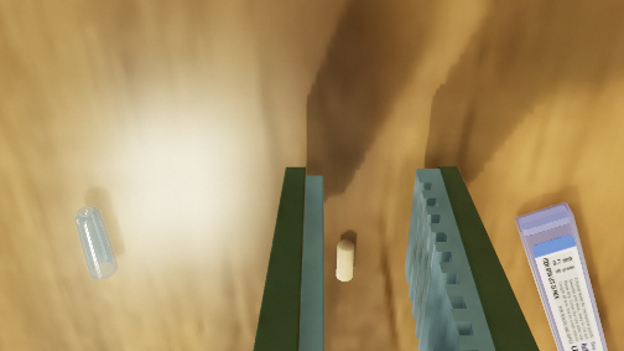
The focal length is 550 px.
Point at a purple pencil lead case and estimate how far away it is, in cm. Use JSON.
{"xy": [570, 333], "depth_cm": 12.6}
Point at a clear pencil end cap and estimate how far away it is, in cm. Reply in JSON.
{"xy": [92, 243], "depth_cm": 11.0}
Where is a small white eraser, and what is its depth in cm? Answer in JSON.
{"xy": [348, 248], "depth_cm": 11.5}
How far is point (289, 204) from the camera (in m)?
0.09
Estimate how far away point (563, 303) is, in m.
0.12
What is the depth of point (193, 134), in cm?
10.3
